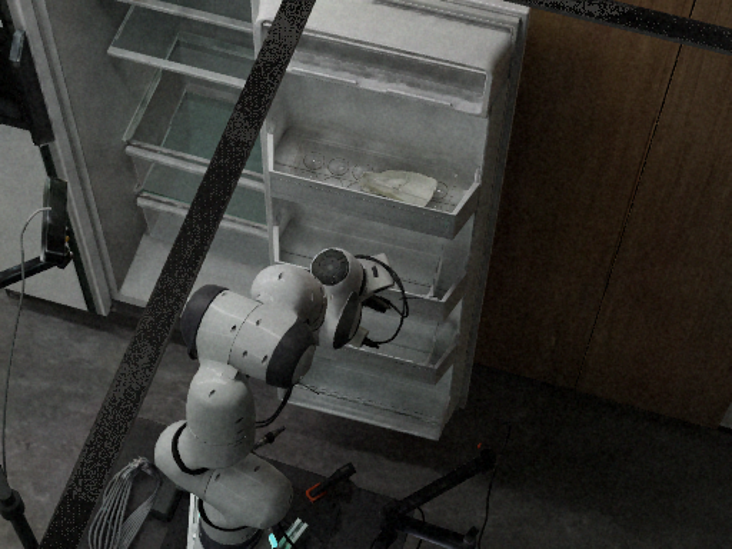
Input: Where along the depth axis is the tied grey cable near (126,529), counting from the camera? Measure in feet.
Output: 9.1
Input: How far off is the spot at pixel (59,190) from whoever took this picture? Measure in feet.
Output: 8.5
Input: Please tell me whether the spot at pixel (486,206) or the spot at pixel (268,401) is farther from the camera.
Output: spot at pixel (268,401)
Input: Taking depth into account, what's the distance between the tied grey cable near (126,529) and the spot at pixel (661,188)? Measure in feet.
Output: 4.3
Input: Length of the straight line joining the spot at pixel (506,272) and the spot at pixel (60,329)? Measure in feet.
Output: 4.4
